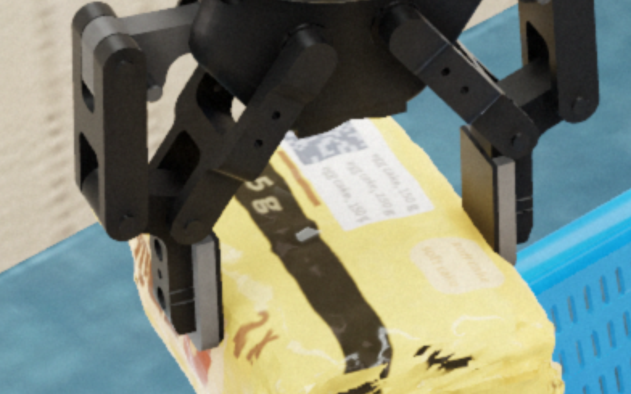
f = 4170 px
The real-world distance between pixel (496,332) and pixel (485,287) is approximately 1.7 cm.
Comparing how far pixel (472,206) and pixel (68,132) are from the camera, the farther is pixel (68,132).
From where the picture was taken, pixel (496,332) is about 110.8 cm away.
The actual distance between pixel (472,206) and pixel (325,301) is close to 5.8 cm.
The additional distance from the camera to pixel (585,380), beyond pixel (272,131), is 32.9 cm.
